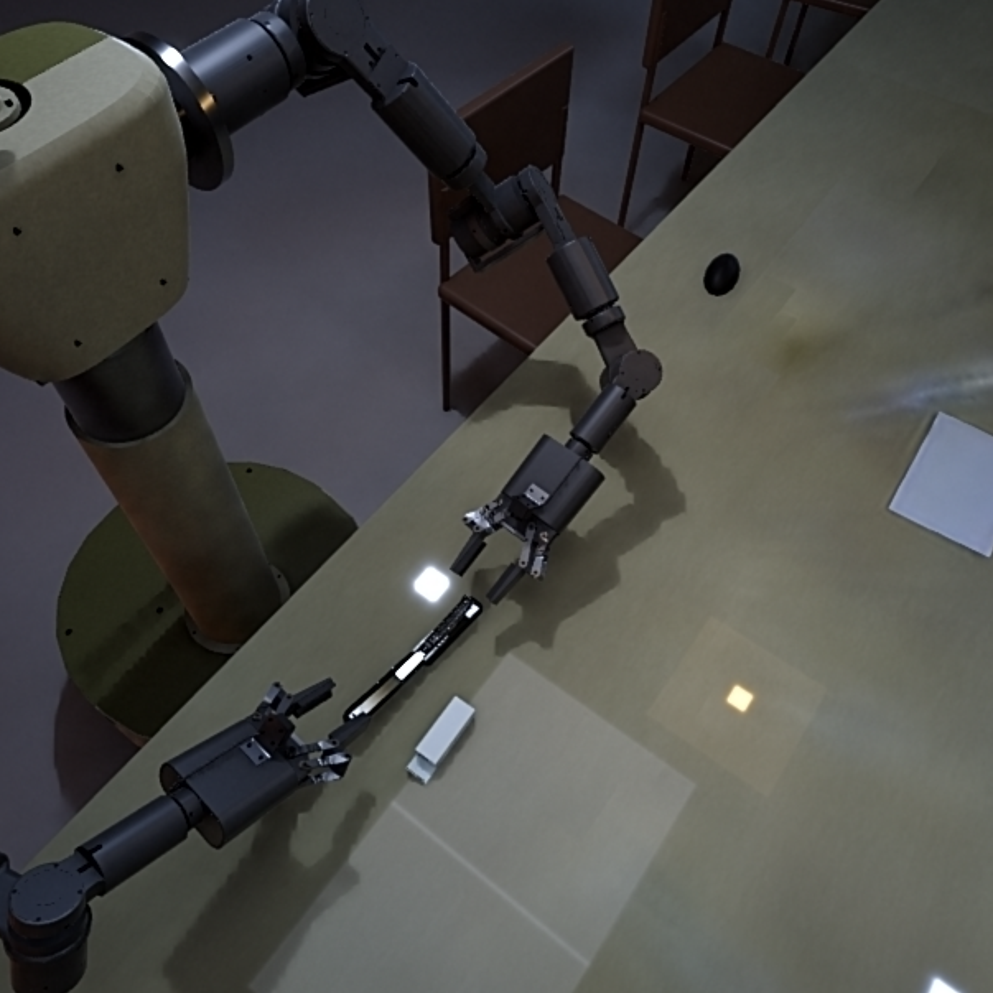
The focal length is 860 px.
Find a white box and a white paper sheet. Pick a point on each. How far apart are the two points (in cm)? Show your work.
White box: at (450, 720), depth ~ 101.9 cm
White paper sheet: at (975, 463), depth ~ 125.1 cm
Difference across the image ~ 82.0 cm
Depth difference = 125.1 - 101.9 = 23.2 cm
Straight-line distance = sqrt(difference across the image**2 + depth difference**2) = sqrt(82.0**2 + 23.2**2) = 85.2 cm
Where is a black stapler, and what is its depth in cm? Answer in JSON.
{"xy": [453, 628], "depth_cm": 109.7}
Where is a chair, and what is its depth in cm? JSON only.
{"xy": [692, 106], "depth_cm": 225.6}
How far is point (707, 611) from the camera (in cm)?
112.1
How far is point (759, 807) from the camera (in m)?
0.983
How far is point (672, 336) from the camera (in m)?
1.398
